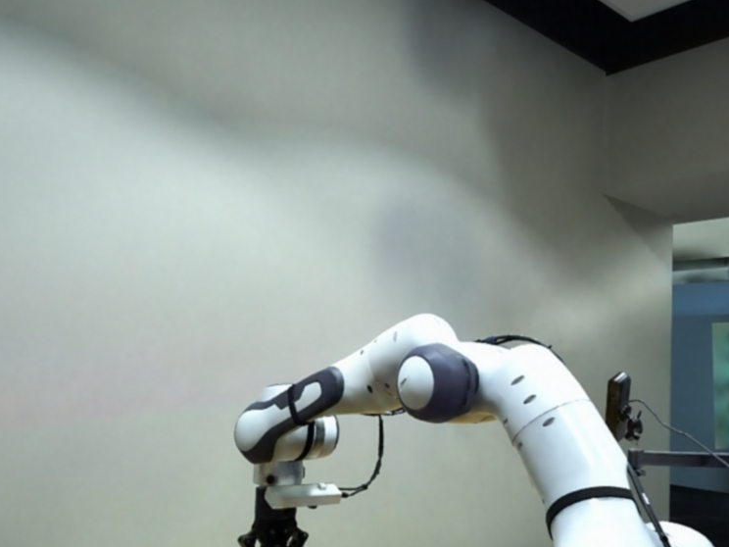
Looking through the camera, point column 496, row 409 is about 89.2 centimeters away.
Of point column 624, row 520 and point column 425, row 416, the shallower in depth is point column 624, row 520.
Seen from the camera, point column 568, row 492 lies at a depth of 78.0 centimeters.
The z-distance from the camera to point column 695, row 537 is 79.1 centimeters.
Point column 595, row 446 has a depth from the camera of 80.2 centimeters.
